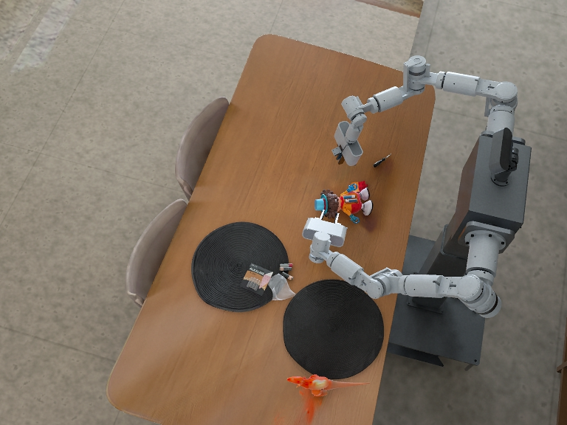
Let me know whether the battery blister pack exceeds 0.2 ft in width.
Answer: Yep
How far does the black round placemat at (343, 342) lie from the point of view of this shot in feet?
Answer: Depth: 8.3 ft.
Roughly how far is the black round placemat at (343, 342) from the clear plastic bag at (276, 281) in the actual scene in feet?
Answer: Close to 1.2 ft.
